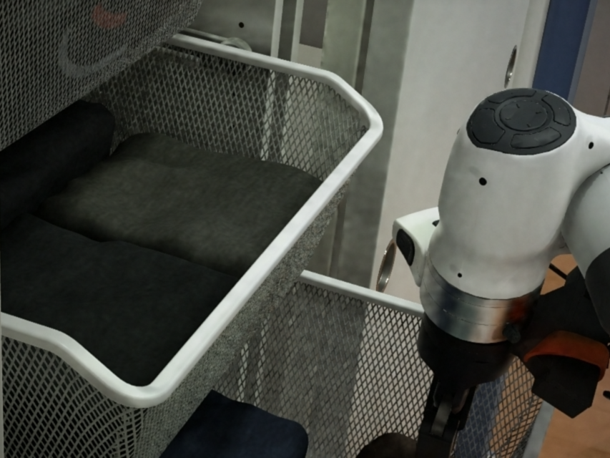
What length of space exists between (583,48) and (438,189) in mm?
570

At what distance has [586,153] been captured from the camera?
2.669ft

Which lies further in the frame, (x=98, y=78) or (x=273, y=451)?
(x=273, y=451)

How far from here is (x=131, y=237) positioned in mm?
902

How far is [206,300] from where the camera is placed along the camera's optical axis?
0.822m

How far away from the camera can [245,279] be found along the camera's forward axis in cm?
76.5

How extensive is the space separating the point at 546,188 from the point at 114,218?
1.060ft

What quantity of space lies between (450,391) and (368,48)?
31.1cm

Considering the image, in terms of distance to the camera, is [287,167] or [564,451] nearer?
[287,167]

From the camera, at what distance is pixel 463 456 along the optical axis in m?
2.157

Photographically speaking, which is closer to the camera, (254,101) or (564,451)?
(254,101)

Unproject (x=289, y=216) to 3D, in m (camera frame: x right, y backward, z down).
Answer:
(-0.012, -0.935, -0.010)

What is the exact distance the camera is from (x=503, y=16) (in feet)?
5.015

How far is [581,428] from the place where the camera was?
2542 mm

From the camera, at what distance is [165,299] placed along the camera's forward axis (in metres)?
0.813

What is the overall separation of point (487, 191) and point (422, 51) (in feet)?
1.115

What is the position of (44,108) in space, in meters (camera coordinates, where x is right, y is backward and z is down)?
(-0.171, -0.802, -0.079)

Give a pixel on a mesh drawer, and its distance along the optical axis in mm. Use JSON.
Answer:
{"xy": [186, 18], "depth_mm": 949}
